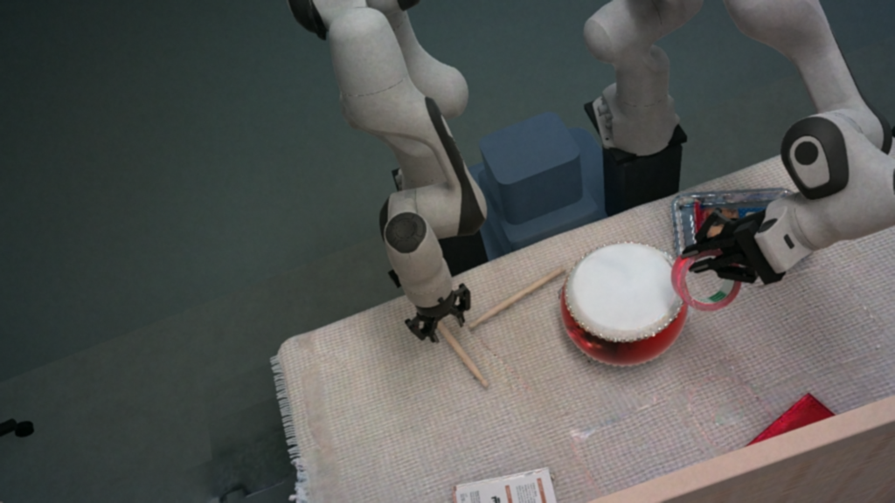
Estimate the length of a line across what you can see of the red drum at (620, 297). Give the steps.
True size: about 23.7 cm
Edge pixels: (602, 244), (644, 363)
Size in pixels = sqrt((644 - 602)^2 + (363 - 244)^2) = 126 px
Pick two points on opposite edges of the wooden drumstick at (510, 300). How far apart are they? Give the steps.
True size: about 23.8 cm
Edge pixels: (468, 327), (564, 267)
Size in pixels = sqrt((564 - 468)^2 + (327 - 267)^2) = 113 px
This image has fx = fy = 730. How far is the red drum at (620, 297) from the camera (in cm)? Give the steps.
Depth = focal length * true size / size in pixels = 730 * 23.7 / 126 = 137.3 cm
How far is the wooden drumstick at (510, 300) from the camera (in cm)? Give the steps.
Depth = focal length * true size / size in pixels = 730 * 23.8 / 113 = 153.8 cm
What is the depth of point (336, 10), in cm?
109.7
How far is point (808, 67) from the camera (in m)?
1.06
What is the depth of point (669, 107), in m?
1.62
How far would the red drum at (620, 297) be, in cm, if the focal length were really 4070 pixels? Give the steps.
Depth = focal length * true size / size in pixels = 4070 * 23.7 / 126 = 765.5 cm
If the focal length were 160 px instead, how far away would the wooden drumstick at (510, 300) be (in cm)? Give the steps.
Depth = focal length * true size / size in pixels = 160 * 23.8 / 113 = 33.7 cm
